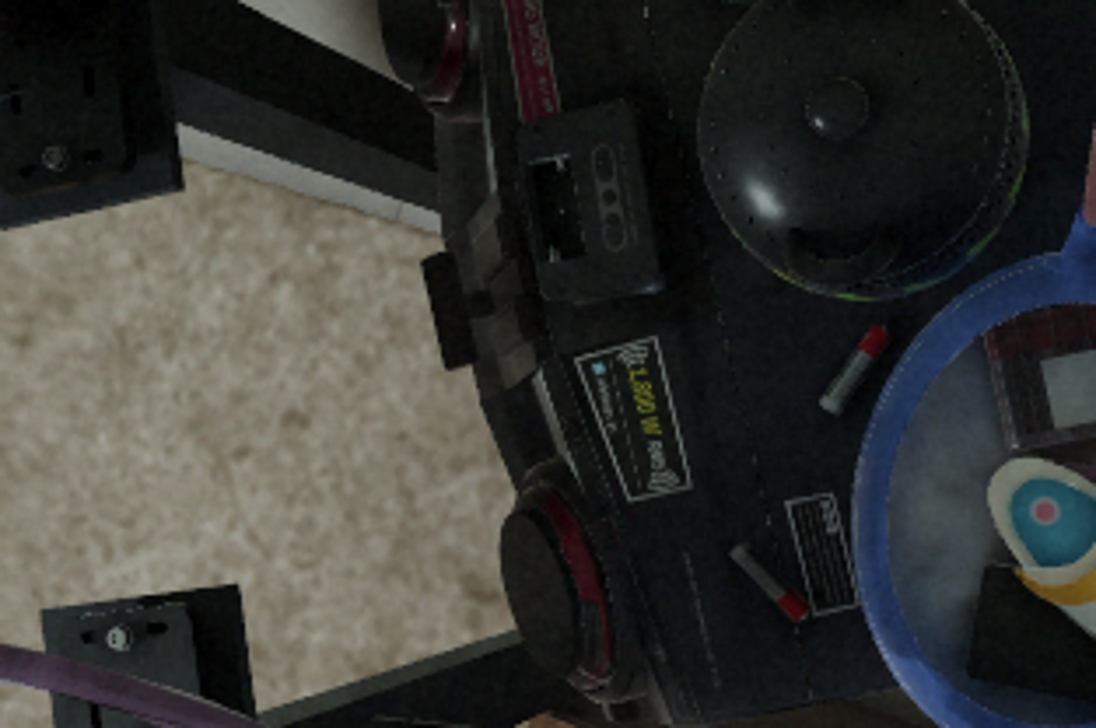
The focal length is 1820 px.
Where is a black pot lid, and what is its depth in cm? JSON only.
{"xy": [866, 131], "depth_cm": 67.0}
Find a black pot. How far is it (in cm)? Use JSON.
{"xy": [933, 271], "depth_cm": 70.1}
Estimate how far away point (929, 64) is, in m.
0.667
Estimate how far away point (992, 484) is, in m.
0.590
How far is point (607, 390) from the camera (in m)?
0.859
